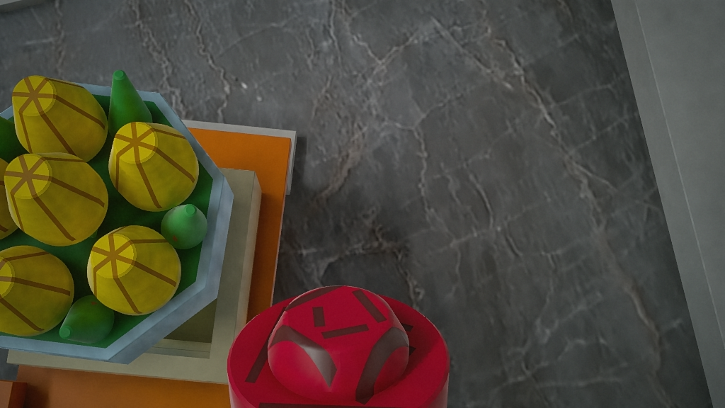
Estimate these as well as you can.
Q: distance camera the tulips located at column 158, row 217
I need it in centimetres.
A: about 14.7 cm
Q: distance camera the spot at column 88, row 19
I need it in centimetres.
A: about 27.0 cm
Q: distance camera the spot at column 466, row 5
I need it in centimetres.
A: about 27.6 cm
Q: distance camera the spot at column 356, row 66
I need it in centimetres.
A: about 26.9 cm
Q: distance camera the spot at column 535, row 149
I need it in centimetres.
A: about 26.4 cm
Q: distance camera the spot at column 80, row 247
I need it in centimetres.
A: about 14.5 cm
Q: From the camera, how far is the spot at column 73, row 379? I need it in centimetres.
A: about 20.0 cm
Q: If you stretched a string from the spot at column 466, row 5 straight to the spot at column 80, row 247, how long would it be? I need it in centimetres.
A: about 17.4 cm
